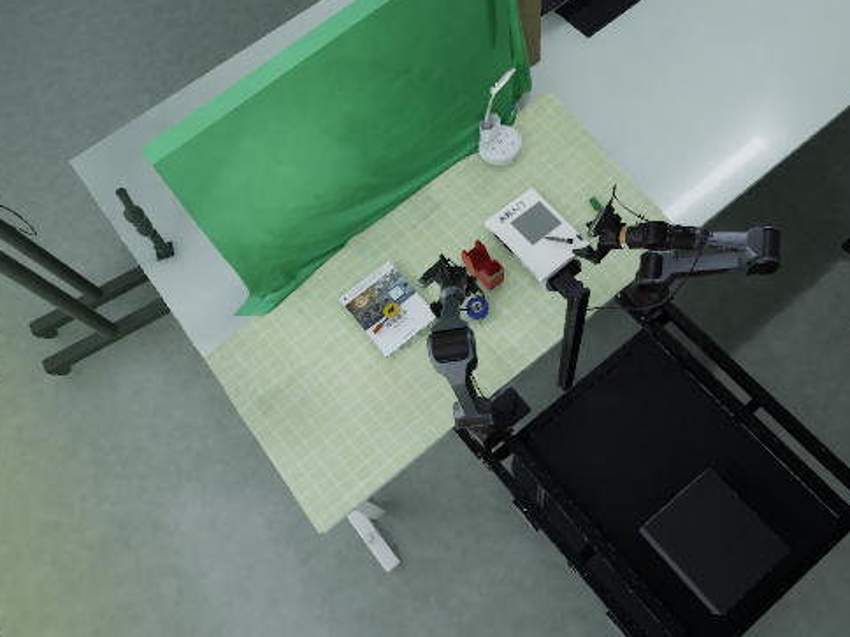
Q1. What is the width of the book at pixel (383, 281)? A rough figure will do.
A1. 0.2 m.

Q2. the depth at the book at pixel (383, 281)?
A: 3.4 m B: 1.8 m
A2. B

